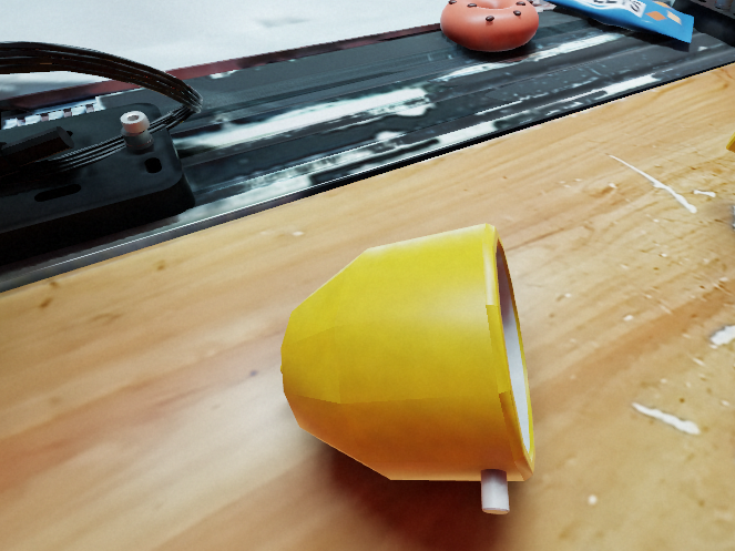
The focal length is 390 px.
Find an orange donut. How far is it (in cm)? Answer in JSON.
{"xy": [463, 23], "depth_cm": 26.2}
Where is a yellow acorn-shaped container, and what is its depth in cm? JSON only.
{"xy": [389, 353], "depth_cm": 7.4}
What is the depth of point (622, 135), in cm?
22.0
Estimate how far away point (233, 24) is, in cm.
27.8
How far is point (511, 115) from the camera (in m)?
0.23
